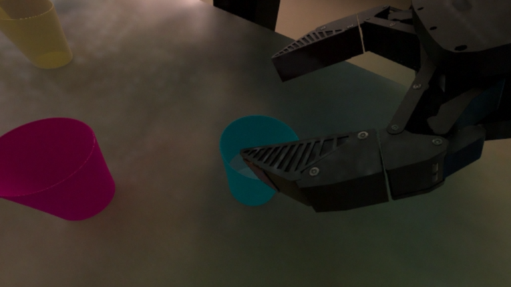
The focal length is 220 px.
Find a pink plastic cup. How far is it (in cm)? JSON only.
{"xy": [68, 183], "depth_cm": 17.6}
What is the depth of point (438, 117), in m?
0.09
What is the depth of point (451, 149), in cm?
8.6
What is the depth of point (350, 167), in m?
0.10
